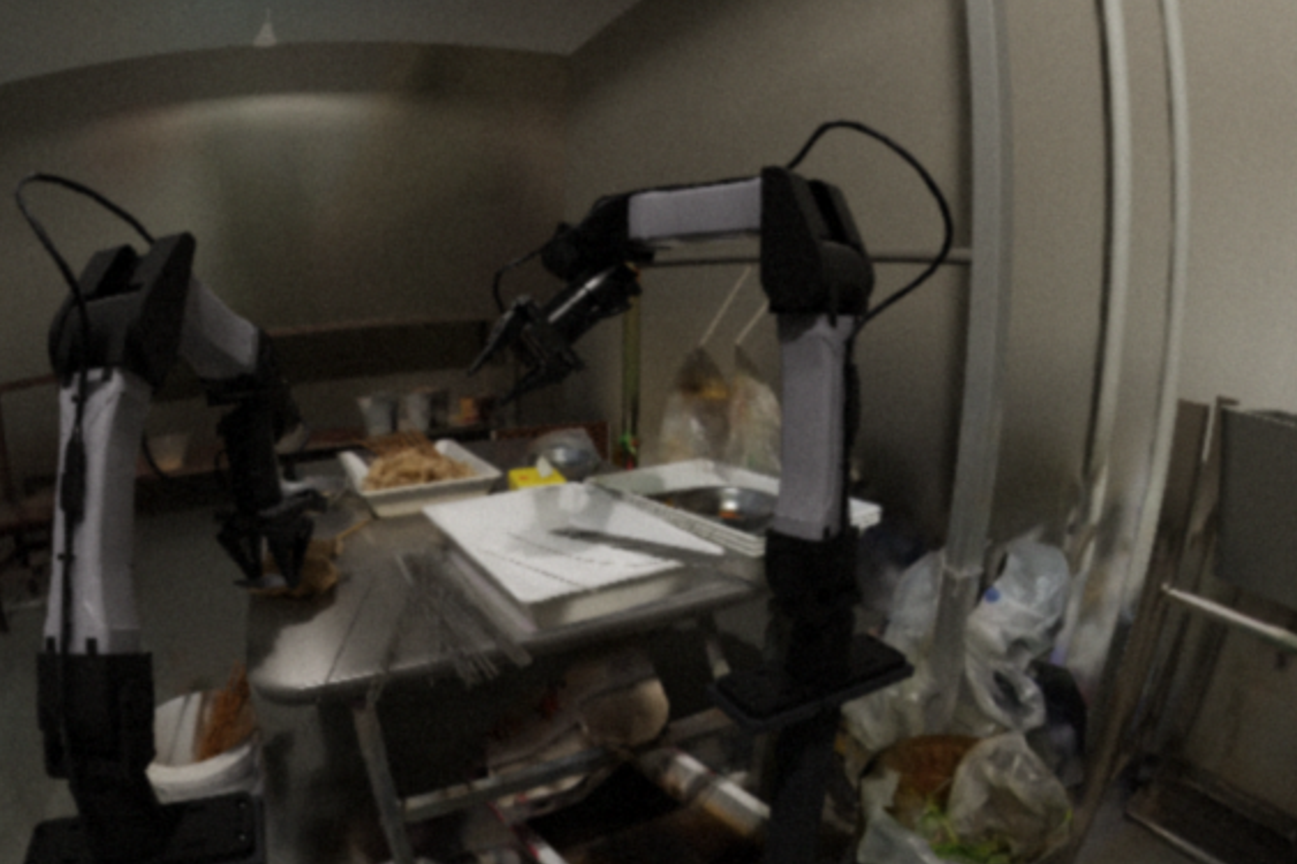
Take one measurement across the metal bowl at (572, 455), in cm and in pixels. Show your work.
Actual span: about 15.0 cm
Edge pixels: (528, 453), (598, 453)
Span in the image = 598 - 528 = 70 px
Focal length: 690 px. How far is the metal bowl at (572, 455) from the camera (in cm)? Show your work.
Depth = focal length * actual span / span in the image = 690 * 15.0 / 70 = 147.9 cm
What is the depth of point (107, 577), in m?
0.351
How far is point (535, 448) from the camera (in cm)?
145.0
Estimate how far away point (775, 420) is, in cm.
117.1
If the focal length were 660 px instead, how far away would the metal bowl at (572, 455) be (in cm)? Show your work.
Depth = focal length * actual span / span in the image = 660 * 15.0 / 70 = 141.4 cm
